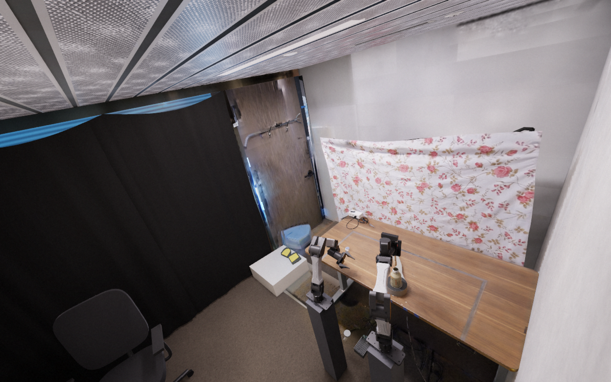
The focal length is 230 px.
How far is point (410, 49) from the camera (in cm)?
206.2
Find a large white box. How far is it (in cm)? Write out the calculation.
Location: (276, 270)
Edges: (261, 283), (297, 252)
Size in pixels = √((297 - 261)² + (283 - 252)²) = 48 px
Real size ≈ 60.2 cm
Distance = focal length · real size / size in pixels = 230 · 60.2 / 48 = 288.5 cm
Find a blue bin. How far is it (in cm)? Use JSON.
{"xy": [301, 236], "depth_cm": 304.7}
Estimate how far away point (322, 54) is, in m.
1.866
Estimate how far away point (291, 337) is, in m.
2.282
